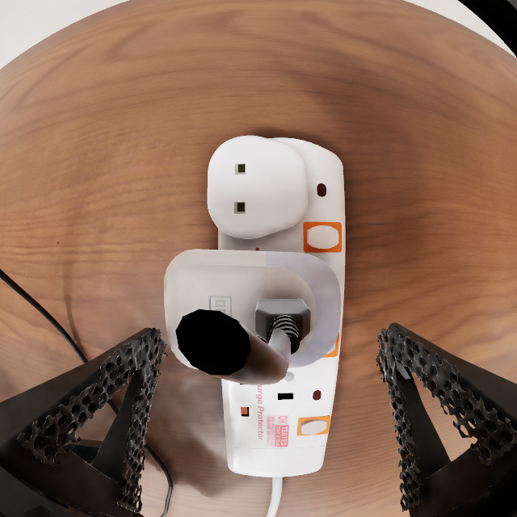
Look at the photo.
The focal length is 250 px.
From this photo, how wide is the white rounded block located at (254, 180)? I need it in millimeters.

48 millimeters.

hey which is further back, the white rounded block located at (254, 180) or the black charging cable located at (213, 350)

The white rounded block.

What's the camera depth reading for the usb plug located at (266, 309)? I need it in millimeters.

68 millimeters.

